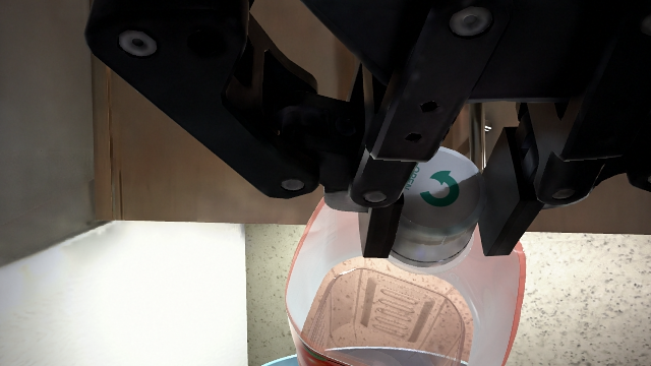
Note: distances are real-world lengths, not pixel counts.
1. Quick check: how far is the spot at column 125, row 326 from the spot at column 499, row 207? No need to be exact. Reply in plain English.
Roughly 71 centimetres in a straight line.
2. So is the spot at column 434, row 75 further from the camera than 4 centimetres, would you say? True or false?
true
3. What's the range from the camera to the spot at column 125, row 326? No need to be exact. Reply in plain English.
76 centimetres or so.
